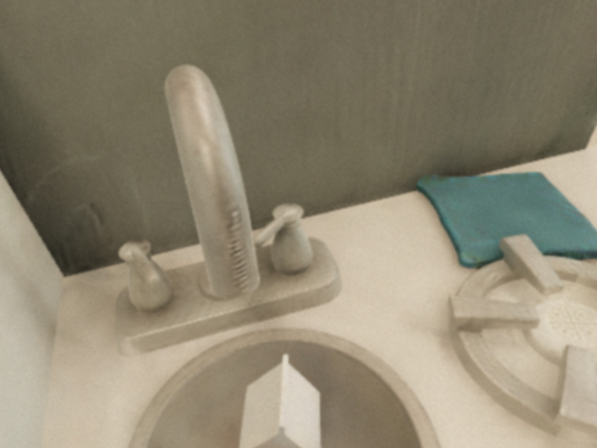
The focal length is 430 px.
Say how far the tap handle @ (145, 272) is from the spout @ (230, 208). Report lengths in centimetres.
10.8 cm
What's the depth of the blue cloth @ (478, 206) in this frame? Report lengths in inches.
The blue cloth @ (478, 206) sits about 13.8 in away.
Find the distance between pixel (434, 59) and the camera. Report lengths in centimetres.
The camera is 32.2 cm from pixel (434, 59).
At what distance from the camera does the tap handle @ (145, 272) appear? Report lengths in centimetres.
Close to 23.3 cm.
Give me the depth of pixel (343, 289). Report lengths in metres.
Around 0.295 m.
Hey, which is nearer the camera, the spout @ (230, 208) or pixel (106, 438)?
It's the spout @ (230, 208).
